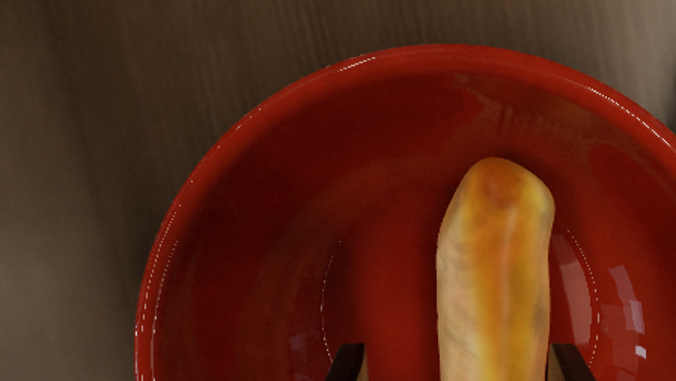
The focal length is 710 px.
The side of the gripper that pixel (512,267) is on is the right.
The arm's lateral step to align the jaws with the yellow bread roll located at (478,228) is 0.006 metres to the right.
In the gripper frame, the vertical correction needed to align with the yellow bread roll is 0.031 metres up.
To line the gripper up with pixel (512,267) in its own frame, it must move 0.021 metres up.
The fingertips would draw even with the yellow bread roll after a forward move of 0.031 metres.
